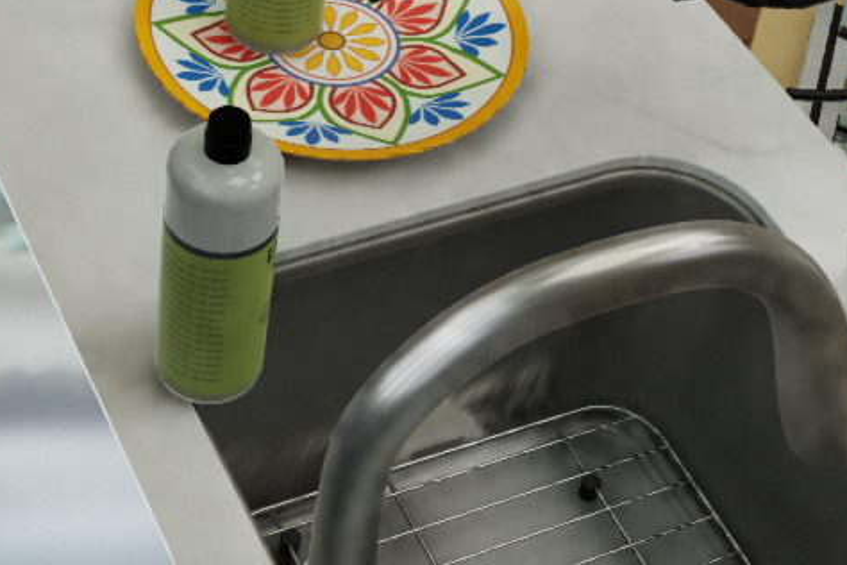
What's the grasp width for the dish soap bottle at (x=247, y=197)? Looks like 6.0 cm.
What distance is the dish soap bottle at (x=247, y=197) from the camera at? The depth is 94.7 cm.
